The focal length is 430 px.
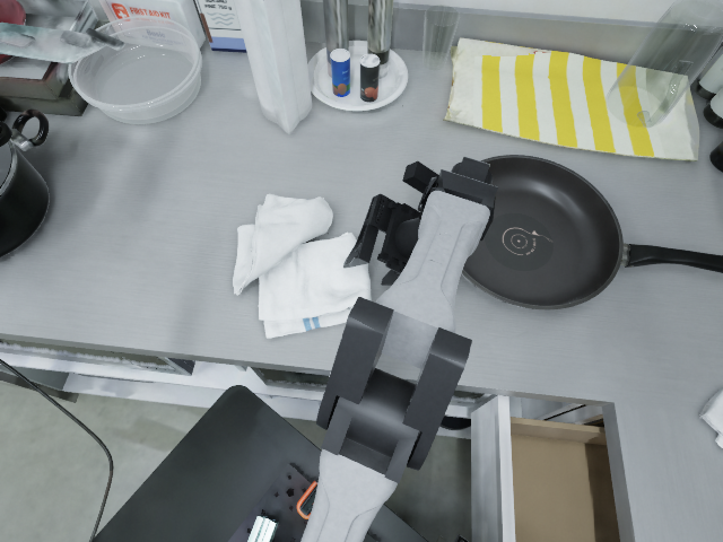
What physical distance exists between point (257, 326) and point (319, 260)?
152 millimetres

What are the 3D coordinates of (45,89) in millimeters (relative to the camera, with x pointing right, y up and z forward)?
(-631, 362, 860)

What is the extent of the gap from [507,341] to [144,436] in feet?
4.45

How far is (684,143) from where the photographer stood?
89.5 cm

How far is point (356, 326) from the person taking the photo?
312 mm

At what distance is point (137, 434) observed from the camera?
4.935ft

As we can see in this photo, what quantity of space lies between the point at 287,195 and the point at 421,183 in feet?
1.06

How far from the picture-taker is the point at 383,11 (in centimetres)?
84.3

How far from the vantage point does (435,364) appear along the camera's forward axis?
303 millimetres

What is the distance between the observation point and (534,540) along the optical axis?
2.478 feet

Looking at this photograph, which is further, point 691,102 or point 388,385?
point 691,102

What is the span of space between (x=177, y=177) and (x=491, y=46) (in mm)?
753

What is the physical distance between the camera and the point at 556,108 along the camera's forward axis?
3.079 feet

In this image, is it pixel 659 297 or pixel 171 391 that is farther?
pixel 171 391

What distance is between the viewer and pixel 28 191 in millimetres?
751

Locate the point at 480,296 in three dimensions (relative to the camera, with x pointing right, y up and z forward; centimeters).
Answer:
(20.6, -4.4, 74.3)

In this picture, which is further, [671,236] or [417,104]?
[417,104]
